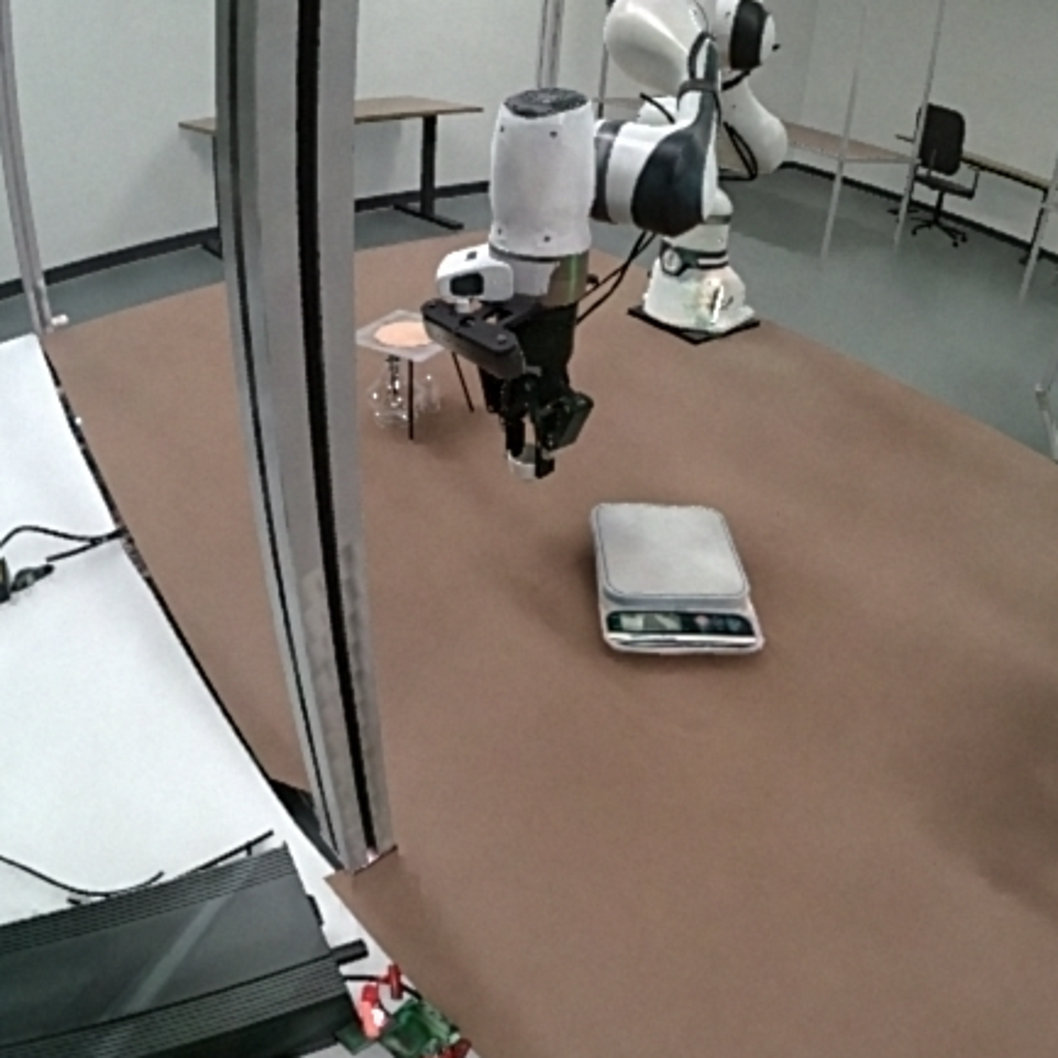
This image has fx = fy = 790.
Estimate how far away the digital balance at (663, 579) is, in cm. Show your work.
True span ≈ 14.8 cm
Edge pixels: (598, 579), (747, 579)
Span in pixels = 747 - 598 = 149 px
Distance from the camera = focal length · true span / span in pixels = 790 · 14.8 / 149 = 78.5 cm
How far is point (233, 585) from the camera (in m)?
0.739
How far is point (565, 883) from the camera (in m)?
0.517
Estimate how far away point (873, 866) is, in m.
0.533
